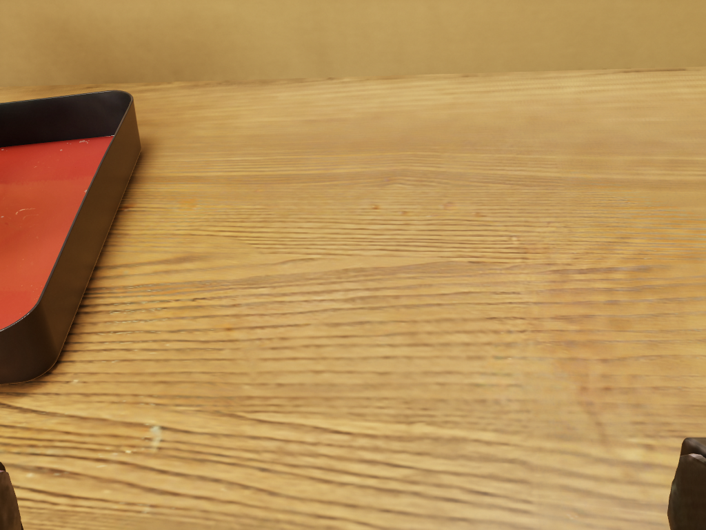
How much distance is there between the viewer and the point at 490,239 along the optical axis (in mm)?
417

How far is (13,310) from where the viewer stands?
0.396 meters

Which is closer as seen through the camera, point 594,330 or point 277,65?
point 594,330

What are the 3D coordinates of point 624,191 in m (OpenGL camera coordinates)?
(0.173, 0.047, -0.441)

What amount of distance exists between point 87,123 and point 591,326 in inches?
16.07

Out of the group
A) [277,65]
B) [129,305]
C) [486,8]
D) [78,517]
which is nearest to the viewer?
[78,517]

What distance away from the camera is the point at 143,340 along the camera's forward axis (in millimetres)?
379

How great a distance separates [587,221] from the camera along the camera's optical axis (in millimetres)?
420

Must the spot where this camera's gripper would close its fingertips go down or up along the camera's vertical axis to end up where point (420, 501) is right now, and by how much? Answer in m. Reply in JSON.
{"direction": "down", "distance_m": 0.067}

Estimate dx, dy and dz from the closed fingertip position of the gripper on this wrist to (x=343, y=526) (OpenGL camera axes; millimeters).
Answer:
(-2, -75, -183)

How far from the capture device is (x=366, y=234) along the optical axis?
1.421 ft

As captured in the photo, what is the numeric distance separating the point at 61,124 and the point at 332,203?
241 mm

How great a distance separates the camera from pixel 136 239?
0.455 metres

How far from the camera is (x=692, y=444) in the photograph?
90 millimetres

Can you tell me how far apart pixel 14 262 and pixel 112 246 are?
58 mm

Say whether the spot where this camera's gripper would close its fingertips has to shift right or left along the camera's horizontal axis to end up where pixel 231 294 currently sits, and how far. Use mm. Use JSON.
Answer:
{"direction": "left", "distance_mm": 69}

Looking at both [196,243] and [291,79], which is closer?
[196,243]

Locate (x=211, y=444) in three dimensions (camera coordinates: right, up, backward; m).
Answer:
(-0.066, -0.083, -0.320)

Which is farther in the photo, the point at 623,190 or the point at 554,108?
the point at 554,108

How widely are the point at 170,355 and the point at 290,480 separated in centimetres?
10.7

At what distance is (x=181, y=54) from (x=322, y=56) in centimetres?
13.1

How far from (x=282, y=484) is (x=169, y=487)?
51 millimetres

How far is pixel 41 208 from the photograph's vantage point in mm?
479

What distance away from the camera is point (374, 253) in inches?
16.43

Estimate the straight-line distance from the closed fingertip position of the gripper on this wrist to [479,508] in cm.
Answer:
20.3

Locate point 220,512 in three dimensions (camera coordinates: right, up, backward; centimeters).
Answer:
(-5.6, -10.5, -29.2)

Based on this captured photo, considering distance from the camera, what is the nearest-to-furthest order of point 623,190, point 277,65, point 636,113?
point 623,190 < point 636,113 < point 277,65
